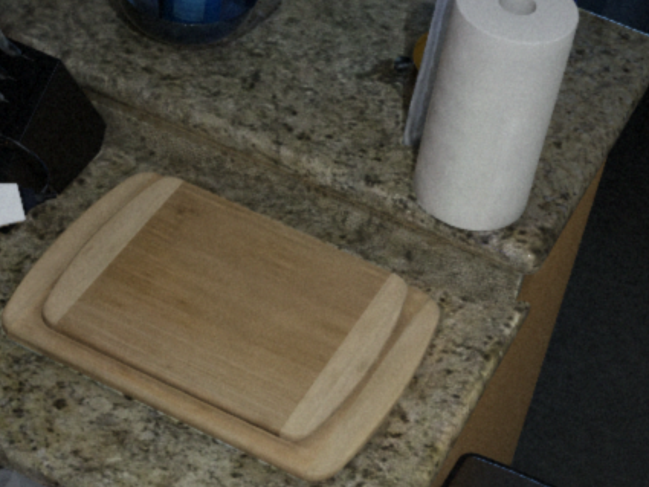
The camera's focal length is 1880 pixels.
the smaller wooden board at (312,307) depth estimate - 2.18 m
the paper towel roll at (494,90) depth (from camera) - 2.05 m
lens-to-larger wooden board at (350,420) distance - 2.08 m
